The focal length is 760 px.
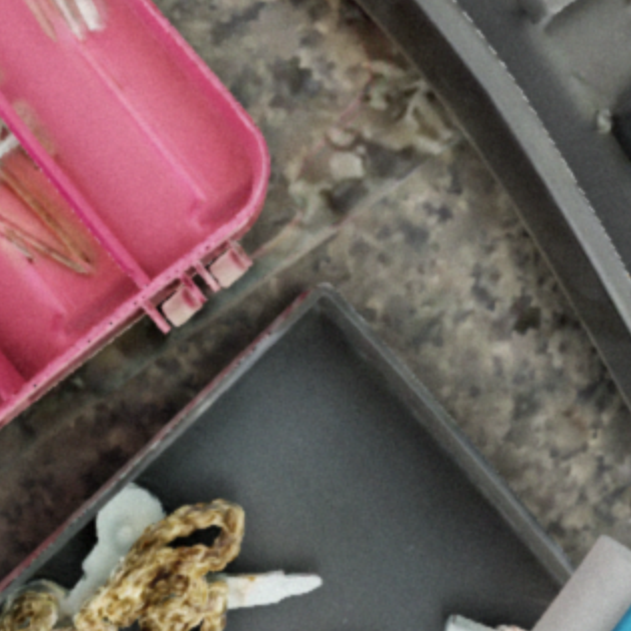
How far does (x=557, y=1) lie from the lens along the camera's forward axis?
0.564 ft

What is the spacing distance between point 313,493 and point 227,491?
0.071ft

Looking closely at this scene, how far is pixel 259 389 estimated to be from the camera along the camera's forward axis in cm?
18.3

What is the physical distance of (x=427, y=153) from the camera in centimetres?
19.1

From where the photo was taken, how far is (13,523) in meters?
0.176

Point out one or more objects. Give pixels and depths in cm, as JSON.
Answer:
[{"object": "tangled braided strand", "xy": [137, 583], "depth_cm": 16.8}]

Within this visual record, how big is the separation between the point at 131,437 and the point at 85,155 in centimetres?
7.1

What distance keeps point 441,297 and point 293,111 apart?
60 millimetres

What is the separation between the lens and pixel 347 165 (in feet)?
0.616

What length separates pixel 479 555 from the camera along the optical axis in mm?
195

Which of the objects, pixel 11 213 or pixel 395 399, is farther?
pixel 395 399

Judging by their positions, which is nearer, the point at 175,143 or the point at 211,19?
the point at 175,143

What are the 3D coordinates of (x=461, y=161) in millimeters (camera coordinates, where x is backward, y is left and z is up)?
(-193, -39, 40)

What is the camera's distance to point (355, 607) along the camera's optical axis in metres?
0.190

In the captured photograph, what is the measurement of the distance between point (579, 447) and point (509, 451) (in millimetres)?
22

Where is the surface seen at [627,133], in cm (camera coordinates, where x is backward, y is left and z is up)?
(-18.3, -8.2, 4.7)

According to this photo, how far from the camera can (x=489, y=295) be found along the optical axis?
0.640 feet
